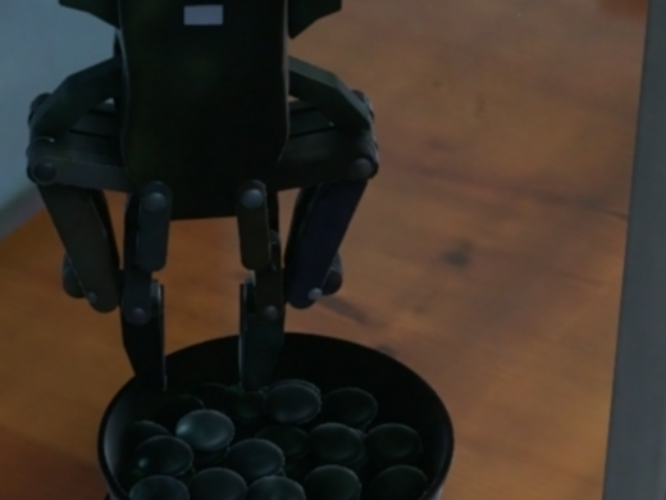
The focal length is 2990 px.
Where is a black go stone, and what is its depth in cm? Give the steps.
Position in the image: (211, 437)
Endpoints: (175, 430), (234, 430)
Apparent size = 234 − 175 = 59 px
Real size ≈ 2.1 cm
Depth = focal length × real size / apparent size = 2990 × 2.1 / 59 = 106.4 cm
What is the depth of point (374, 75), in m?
1.372
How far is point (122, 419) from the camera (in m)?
1.081
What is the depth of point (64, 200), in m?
1.006
